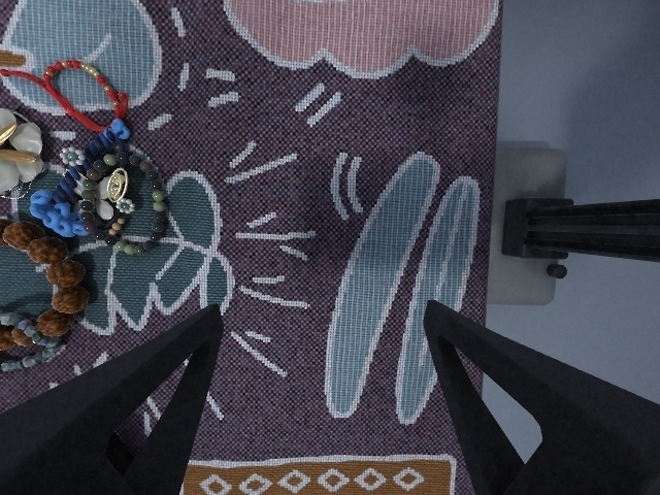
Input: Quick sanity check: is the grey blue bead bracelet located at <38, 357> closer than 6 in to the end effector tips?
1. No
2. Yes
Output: 1
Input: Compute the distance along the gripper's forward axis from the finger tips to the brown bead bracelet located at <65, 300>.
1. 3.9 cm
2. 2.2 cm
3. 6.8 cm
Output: 3
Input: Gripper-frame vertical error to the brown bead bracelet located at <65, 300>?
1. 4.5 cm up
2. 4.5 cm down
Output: 2
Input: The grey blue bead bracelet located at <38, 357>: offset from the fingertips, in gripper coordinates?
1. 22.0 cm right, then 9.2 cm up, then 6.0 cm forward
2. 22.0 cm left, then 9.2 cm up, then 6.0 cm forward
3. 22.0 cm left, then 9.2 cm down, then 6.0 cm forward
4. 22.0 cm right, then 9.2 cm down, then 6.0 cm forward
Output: 3
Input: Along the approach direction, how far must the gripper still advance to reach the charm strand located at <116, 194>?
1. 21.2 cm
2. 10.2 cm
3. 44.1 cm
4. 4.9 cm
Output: 2
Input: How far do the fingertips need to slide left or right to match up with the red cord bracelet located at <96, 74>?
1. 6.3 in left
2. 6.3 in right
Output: 1
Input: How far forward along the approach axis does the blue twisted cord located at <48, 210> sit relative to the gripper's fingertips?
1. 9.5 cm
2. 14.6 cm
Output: 1
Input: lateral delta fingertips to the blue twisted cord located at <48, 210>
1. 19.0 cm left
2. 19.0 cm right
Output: 1
